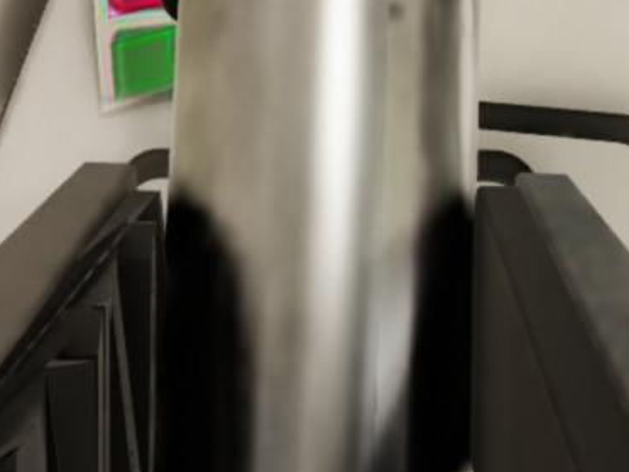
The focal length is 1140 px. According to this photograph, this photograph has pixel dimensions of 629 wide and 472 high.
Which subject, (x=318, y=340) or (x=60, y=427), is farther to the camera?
(x=318, y=340)

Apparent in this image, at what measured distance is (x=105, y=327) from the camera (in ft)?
0.198

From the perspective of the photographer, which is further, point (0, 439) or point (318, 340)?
point (318, 340)

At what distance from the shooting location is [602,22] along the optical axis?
18.0 cm

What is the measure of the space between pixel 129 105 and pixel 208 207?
13.1 cm

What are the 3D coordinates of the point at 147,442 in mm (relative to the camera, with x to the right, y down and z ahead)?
(-10, 13, 71)

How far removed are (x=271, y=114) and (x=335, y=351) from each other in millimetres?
16

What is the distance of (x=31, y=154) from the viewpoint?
20.8cm

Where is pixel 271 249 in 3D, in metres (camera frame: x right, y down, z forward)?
(-0.003, 0.001, 0.074)

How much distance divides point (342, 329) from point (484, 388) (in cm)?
1.0

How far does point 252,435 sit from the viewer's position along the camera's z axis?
0.073 metres

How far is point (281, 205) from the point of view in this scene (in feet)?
0.245

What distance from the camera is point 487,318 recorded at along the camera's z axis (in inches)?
2.90

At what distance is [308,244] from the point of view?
74 millimetres

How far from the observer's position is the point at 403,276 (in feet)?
0.249

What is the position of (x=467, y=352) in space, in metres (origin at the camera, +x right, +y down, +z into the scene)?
(0.011, 0.008, 0.081)

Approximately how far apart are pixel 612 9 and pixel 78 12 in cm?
9.4

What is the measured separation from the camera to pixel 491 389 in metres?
0.071

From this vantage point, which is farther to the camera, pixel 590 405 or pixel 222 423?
pixel 222 423

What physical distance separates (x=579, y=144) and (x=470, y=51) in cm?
9.7

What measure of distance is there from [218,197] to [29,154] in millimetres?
140
